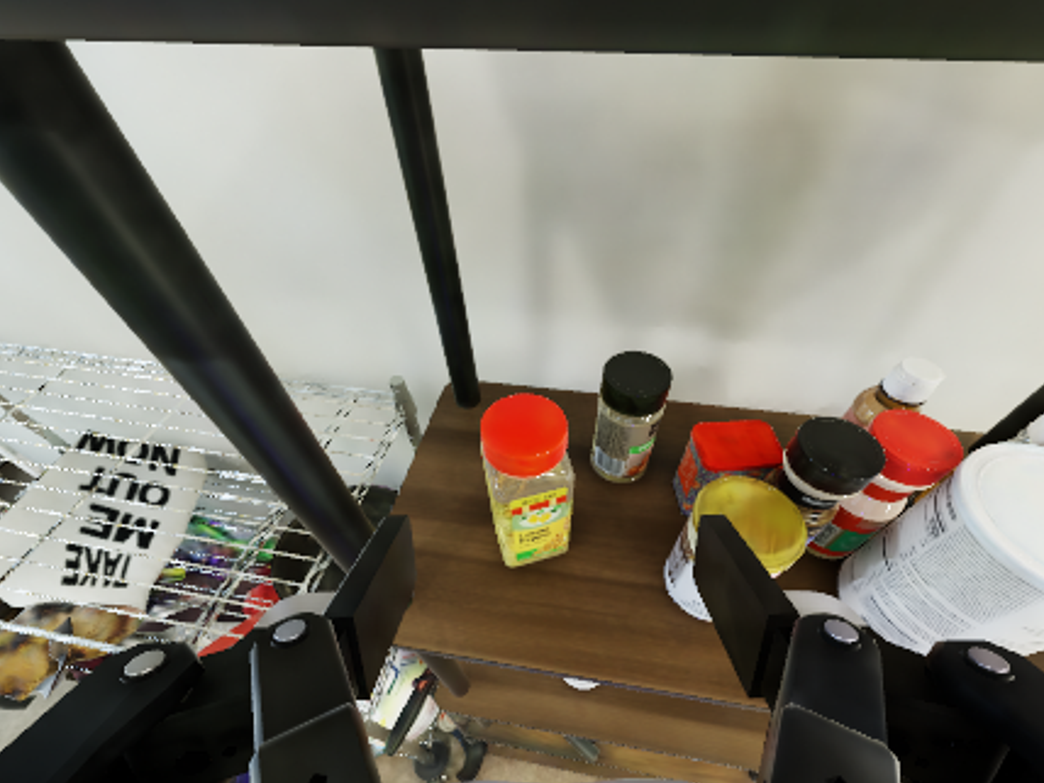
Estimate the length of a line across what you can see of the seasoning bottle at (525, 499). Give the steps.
True size: about 6.2 cm
Edges: (490, 506), (573, 491)
Apparent size = sqrt((573 - 490)^2 + (506 - 491)^2) = 84 px
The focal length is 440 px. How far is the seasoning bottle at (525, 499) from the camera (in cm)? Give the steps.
Distance from the camera = focal length * true size / apparent size = 440 * 6.2 / 84 = 32.5 cm
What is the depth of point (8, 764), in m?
0.05
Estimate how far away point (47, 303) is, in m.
0.69
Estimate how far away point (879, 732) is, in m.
0.06
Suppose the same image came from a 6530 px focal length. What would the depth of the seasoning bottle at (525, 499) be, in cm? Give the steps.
Distance from the camera = focal length * true size / apparent size = 6530 * 6.2 / 84 = 482.0 cm
